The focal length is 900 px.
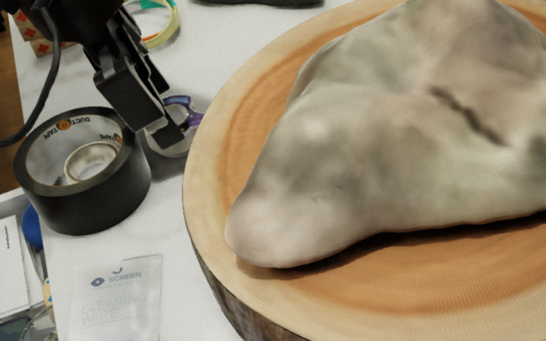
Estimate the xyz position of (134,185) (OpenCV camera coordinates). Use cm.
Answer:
(-10.8, 1.2, 69.7)

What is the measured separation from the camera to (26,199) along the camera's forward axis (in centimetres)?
103.8

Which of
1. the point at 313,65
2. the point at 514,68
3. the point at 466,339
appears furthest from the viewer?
the point at 313,65

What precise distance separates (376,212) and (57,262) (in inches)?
10.93

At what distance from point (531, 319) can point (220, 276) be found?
0.625 ft

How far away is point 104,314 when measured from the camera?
0.639 m

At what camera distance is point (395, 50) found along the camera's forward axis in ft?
1.931

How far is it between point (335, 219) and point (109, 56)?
220 mm

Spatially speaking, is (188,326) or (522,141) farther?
(188,326)

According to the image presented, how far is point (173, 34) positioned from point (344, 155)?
1.199ft

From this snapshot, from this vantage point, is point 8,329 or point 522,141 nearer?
point 522,141

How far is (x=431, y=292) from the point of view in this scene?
0.528m

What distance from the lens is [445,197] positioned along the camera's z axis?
0.532 metres

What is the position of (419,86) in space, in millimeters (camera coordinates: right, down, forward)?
(93, -54, 570)

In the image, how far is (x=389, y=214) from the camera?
0.534 m

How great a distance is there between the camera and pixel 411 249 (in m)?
0.551

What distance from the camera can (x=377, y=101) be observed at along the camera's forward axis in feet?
1.832
